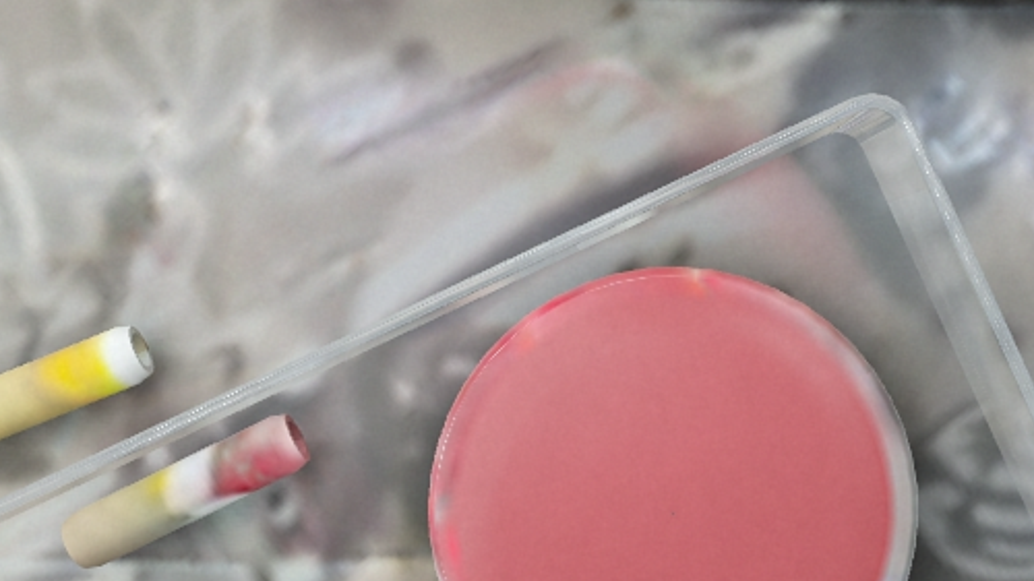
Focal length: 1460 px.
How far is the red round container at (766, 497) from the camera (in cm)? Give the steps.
True span ≈ 4.7 cm
Edges: (428, 509), (917, 509)
Apparent span = 917 - 428 = 489 px
Distance from the camera = focal length × true span / apparent span = 1460 × 4.7 / 489 = 14.0 cm
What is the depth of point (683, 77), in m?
0.15
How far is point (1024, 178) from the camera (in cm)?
14.7
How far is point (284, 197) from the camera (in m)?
0.15
